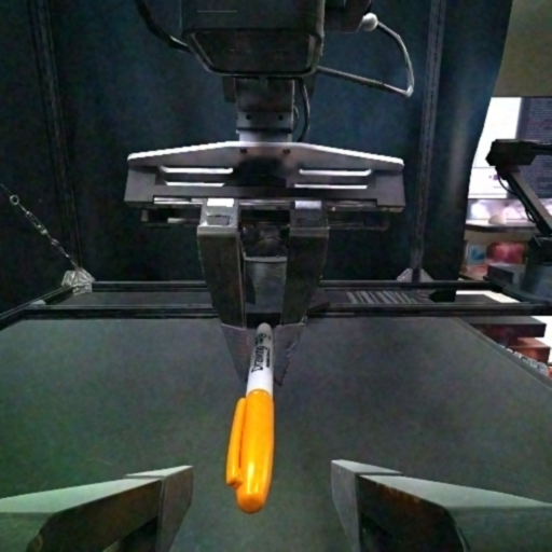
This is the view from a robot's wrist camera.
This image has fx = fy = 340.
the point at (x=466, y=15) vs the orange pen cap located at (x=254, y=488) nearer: orange pen cap located at (x=254, y=488)
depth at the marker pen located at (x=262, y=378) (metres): 0.155
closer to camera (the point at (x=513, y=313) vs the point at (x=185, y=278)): point at (x=513, y=313)
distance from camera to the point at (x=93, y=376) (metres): 0.392
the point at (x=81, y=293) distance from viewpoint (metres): 0.727
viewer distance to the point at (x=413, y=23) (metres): 0.652
